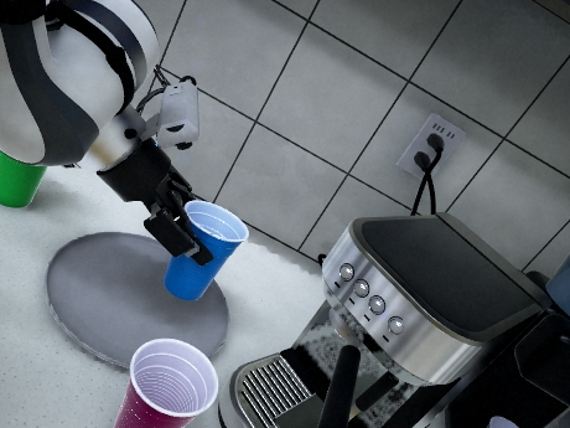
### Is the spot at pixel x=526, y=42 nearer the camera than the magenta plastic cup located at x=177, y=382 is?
No.

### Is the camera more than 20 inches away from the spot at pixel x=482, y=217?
Yes.

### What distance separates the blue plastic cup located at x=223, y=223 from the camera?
Approximately 27 inches.

